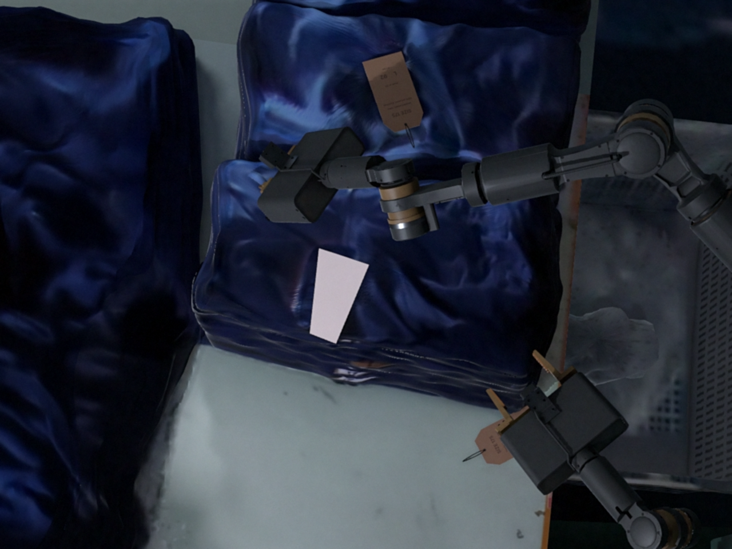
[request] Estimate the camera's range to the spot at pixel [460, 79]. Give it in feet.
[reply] 6.6
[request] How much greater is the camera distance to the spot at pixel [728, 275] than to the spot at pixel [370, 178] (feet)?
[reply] 3.4
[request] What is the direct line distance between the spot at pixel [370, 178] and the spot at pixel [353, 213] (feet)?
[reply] 0.7
